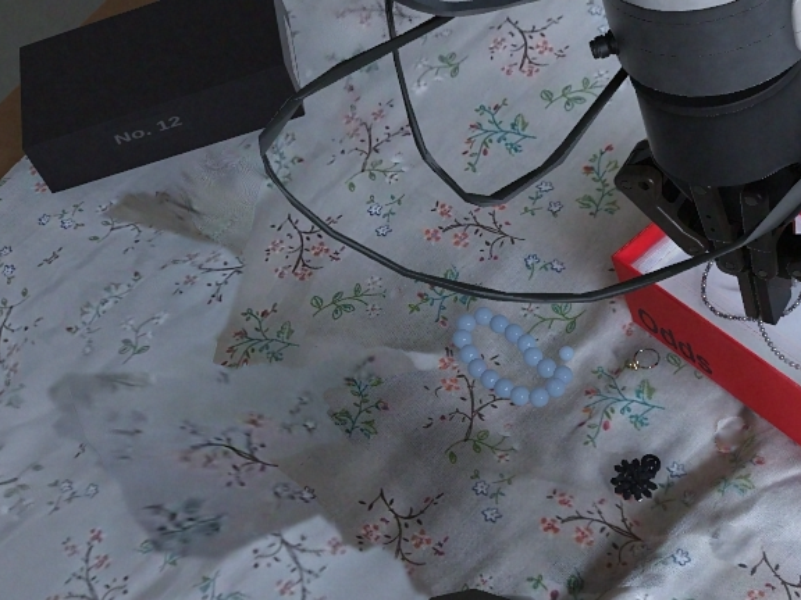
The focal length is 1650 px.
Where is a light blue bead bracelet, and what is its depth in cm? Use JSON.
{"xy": [520, 393], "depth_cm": 91.2}
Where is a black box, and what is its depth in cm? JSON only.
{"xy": [107, 100], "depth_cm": 109.7}
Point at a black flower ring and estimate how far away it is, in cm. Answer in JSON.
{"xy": [640, 475], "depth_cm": 86.2}
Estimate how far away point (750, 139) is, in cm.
70.3
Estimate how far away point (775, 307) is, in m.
0.823
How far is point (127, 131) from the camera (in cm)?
109.6
